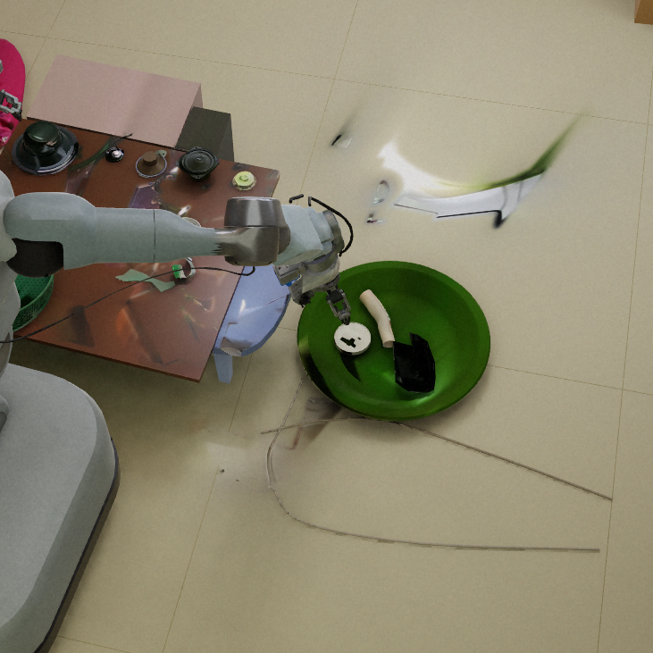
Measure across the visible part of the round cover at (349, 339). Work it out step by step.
Real span ≈ 8.1 cm
Opposite edges: (334, 339), (370, 339)
Span in pixels = 370 - 334 = 36 px
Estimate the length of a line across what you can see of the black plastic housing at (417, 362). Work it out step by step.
Real span ≈ 8.9 cm
Opposite edges: (394, 364), (434, 361)
Span in pixels = √((434 - 394)² + (364 - 361)²) = 40 px
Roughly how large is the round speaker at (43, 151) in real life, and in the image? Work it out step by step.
Real span ≈ 12.3 cm
Opposite edges: (35, 174), (54, 125)
Span in pixels = √((54 - 35)² + (174 - 125)²) = 53 px
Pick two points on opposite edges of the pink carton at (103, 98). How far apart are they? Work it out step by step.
Real span ≈ 37.8 cm
Opposite edges: (41, 86), (188, 116)
Span in pixels = √((188 - 41)² + (116 - 86)²) = 150 px
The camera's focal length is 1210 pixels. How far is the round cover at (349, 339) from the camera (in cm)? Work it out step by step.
Distance = focal length × real span / span in pixels = 1210 × 8.1 / 36 = 272.2 cm
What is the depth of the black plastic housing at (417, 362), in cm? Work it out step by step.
Distance = focal length × real span / span in pixels = 1210 × 8.9 / 40 = 269.2 cm
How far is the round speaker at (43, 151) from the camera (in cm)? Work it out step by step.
Distance = focal length × real span / span in pixels = 1210 × 12.3 / 53 = 280.8 cm
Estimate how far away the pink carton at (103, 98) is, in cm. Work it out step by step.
Distance = focal length × real span / span in pixels = 1210 × 37.8 / 150 = 304.9 cm
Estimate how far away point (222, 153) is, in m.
2.836
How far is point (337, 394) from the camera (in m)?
2.562
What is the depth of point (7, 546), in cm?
215.9
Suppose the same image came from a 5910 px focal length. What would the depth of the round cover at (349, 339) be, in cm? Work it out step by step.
Distance = focal length × real span / span in pixels = 5910 × 8.1 / 36 = 1329.8 cm
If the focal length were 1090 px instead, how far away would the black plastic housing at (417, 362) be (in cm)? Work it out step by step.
Distance = focal length × real span / span in pixels = 1090 × 8.9 / 40 = 242.5 cm
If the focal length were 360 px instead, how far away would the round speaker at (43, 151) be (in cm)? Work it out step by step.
Distance = focal length × real span / span in pixels = 360 × 12.3 / 53 = 83.5 cm
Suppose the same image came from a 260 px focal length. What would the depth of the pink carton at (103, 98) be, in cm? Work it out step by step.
Distance = focal length × real span / span in pixels = 260 × 37.8 / 150 = 65.5 cm
